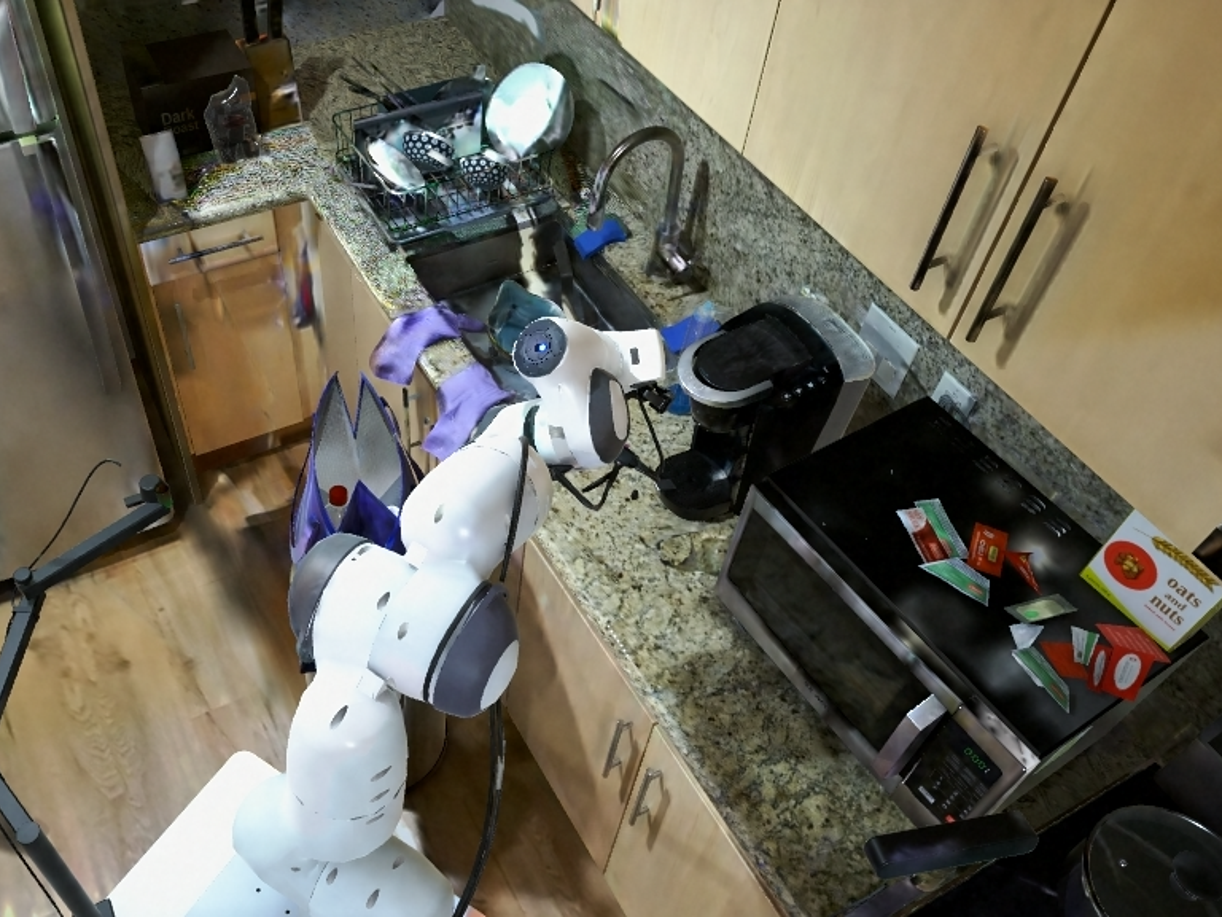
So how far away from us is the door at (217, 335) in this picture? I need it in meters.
2.55 metres.

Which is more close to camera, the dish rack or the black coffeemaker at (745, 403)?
The black coffeemaker is nearer the lens.

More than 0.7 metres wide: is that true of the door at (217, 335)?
no

